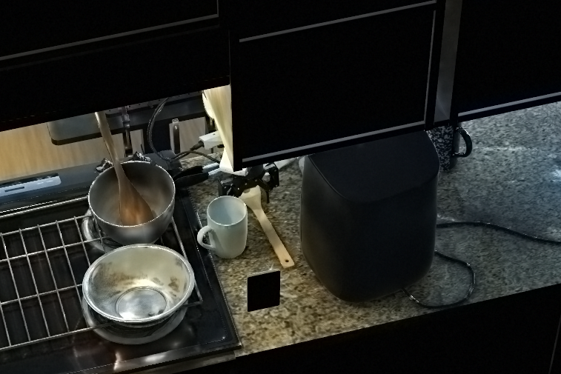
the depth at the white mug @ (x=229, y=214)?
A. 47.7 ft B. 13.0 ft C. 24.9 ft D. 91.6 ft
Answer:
B
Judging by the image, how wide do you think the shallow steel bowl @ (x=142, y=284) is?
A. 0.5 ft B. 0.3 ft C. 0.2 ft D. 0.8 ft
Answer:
D
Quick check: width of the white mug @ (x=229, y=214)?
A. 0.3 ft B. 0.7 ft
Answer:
A
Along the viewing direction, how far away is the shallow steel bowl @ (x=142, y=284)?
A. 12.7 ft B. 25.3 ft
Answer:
A
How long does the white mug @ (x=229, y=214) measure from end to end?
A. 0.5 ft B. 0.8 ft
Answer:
A
